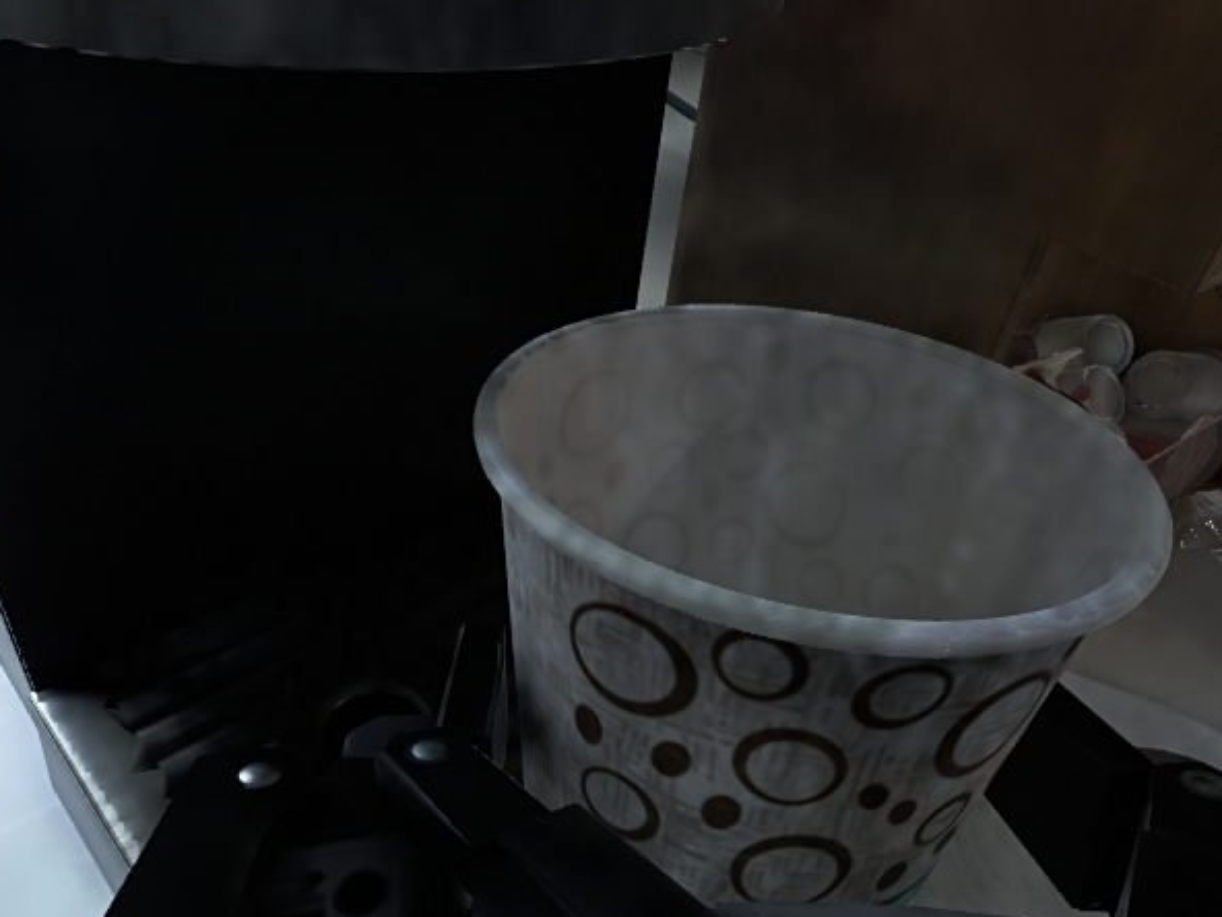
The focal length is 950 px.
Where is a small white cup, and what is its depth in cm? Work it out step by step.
Pixel: (1196, 376)
Endpoints: (1182, 353), (1182, 416)
Size in pixels = 416 - 353 = 63 px
Actual size ≈ 2.4 cm
Depth = focal length × actual size / size in pixels = 950 × 2.4 / 63 = 36.2 cm
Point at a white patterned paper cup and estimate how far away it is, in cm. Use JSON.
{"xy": [709, 521], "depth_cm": 18.1}
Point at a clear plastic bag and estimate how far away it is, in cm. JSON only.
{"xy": [1194, 527], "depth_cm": 34.3}
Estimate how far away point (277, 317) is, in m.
0.22
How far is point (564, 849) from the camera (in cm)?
8.8
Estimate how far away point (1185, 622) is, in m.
0.34
